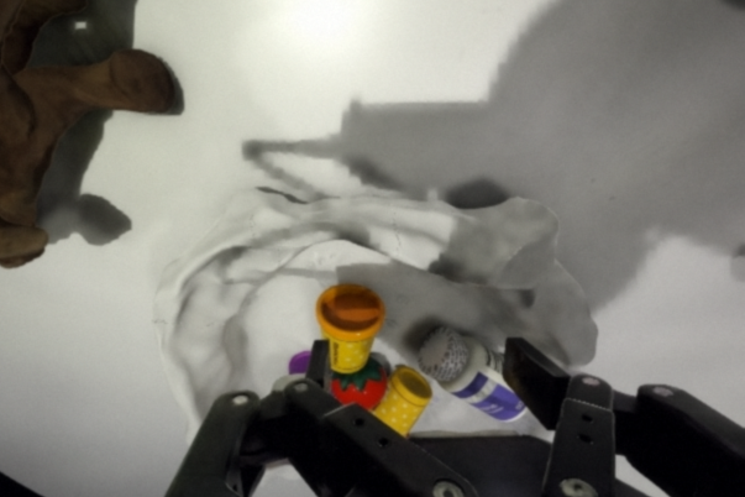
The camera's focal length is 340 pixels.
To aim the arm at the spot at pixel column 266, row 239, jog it 7.7 cm left and 4.9 cm up.
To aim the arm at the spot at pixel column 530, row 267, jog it 6.7 cm right and 3.5 cm up.
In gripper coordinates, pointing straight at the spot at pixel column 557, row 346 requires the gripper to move down.
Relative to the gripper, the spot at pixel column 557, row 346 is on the right.
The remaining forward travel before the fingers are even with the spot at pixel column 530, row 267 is 2.2 cm.
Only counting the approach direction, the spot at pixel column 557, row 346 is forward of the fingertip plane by 4.6 cm.
